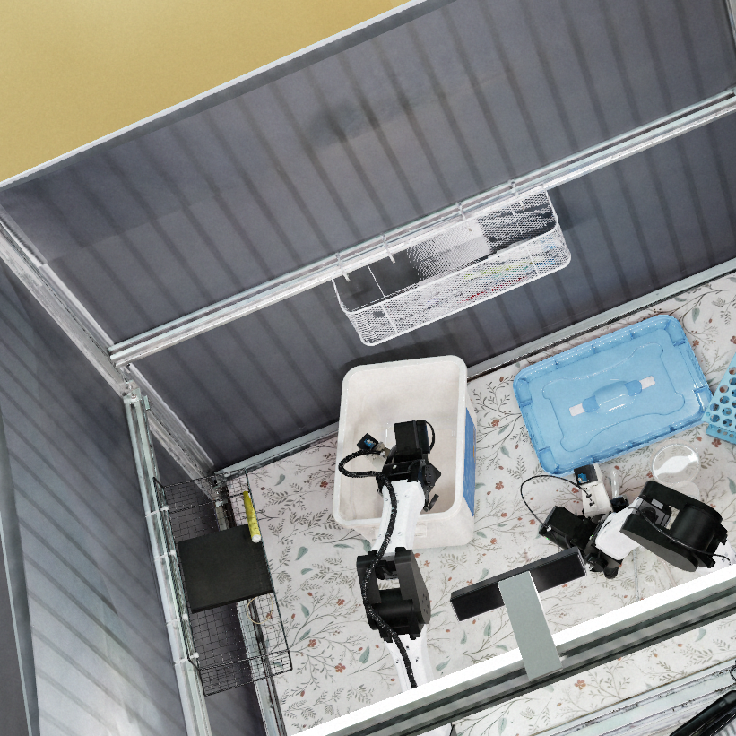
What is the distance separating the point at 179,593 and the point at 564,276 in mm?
933

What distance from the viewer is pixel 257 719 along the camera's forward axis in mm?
3119

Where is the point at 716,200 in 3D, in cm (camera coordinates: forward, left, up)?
(312.8, -63.3, 30.4)

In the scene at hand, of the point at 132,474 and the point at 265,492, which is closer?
the point at 132,474

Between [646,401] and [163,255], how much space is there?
933 millimetres

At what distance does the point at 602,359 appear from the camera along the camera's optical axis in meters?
3.23

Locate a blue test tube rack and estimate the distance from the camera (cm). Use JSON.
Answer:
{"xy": [716, 397], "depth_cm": 305.9}

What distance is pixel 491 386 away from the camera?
129.46 inches

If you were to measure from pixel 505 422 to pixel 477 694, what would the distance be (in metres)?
1.29

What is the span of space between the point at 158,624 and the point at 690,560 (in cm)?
84.7

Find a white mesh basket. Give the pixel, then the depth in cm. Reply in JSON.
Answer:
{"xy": [428, 296], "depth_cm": 299.5}

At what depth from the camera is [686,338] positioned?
3.18 m

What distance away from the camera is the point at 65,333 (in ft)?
9.50

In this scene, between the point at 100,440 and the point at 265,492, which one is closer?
the point at 100,440

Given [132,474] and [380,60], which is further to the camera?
[132,474]

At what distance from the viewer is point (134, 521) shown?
2.86 m

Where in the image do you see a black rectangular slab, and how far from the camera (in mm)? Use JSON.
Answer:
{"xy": [210, 586], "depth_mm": 2909}

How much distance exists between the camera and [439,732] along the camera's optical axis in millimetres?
2775

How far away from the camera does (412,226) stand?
116.14 inches

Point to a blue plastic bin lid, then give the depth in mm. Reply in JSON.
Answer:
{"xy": [580, 412], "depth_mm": 3188}

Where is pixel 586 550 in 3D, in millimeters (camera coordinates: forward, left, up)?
(2834, -358, -299)
